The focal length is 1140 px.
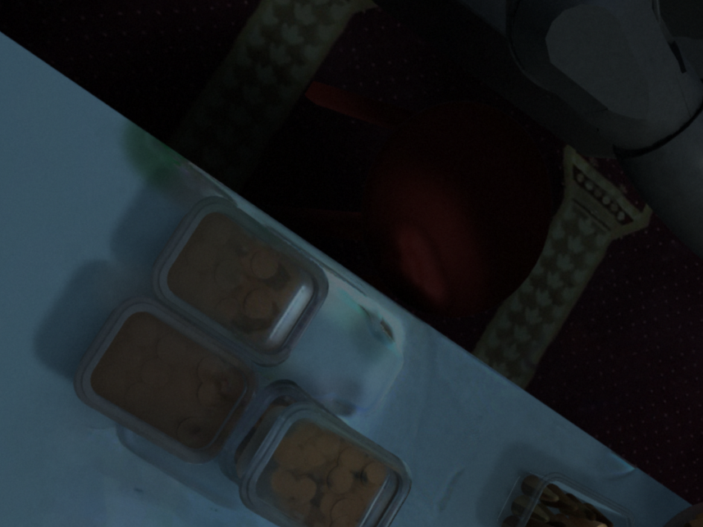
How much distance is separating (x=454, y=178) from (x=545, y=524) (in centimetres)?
48.6

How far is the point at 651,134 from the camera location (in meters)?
0.93

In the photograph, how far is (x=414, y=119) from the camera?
1272 millimetres

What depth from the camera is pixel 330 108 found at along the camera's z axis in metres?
1.55

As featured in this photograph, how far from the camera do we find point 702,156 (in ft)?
3.04

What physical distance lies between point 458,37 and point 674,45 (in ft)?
1.93

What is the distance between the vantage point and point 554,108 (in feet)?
5.25

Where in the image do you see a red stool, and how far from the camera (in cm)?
(468, 229), 131.7 cm

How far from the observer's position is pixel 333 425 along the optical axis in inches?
29.73

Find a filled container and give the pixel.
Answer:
[164, 397]

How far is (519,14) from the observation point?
894 mm

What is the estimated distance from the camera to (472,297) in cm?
133.1

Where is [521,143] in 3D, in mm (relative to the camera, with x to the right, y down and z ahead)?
(197, -140, 1334)

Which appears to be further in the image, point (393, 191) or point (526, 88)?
point (526, 88)

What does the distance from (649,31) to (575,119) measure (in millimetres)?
720

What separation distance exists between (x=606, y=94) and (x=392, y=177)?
0.40 meters

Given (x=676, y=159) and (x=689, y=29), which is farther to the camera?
(x=689, y=29)

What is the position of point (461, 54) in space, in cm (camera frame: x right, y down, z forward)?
(15.0, -28.7, 157.8)
